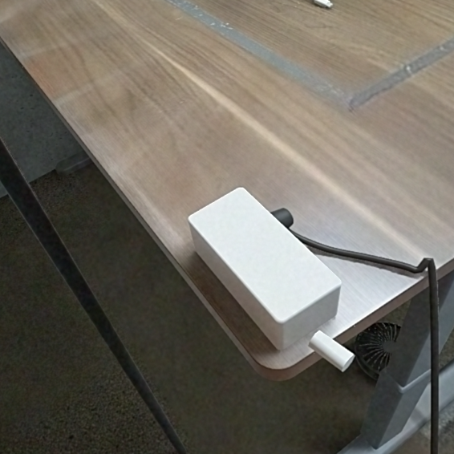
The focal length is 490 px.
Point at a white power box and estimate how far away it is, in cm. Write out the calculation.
Location: (223, 230)
Opposite edges: (219, 199), (315, 329)
Span in pixels = √((315 - 219)² + (329 - 199)²) = 162 px
Real span ≈ 14.1 cm
Distance = focal length × real span / span in pixels = 490 × 14.1 / 162 = 42.6 cm
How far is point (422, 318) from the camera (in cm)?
66.3
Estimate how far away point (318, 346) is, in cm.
36.8
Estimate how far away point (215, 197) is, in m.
0.522
